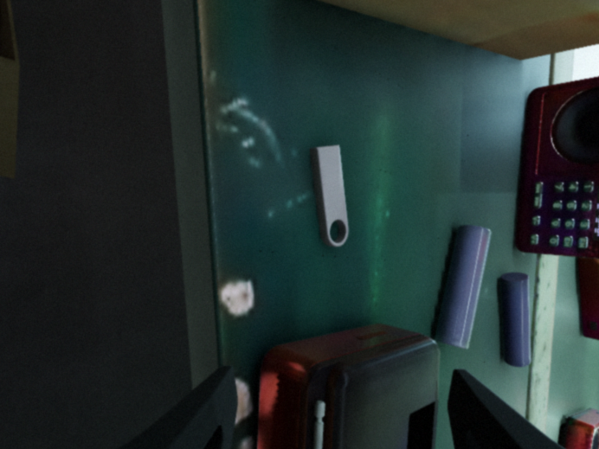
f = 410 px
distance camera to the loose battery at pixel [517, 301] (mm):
262
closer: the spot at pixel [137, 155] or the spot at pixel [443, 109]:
spot at pixel [443, 109]
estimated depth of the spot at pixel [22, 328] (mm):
720
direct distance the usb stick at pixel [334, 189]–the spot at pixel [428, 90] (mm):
87
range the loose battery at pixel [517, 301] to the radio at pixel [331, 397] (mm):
196
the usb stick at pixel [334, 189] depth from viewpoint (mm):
154
